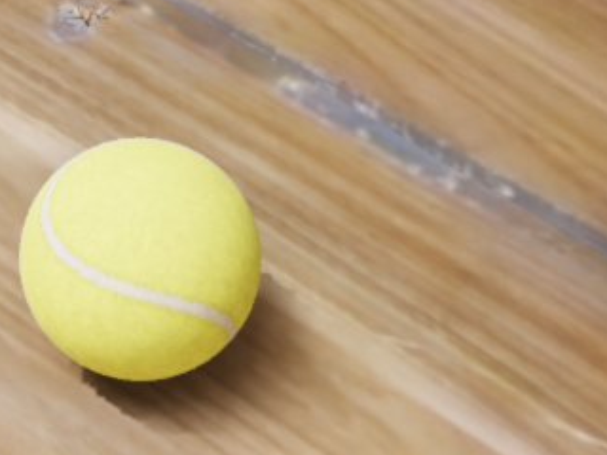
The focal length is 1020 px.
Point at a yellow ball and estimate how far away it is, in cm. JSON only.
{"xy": [177, 266], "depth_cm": 24.4}
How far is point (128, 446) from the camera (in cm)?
28.3
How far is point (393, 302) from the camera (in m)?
0.320
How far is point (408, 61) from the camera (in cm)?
37.5
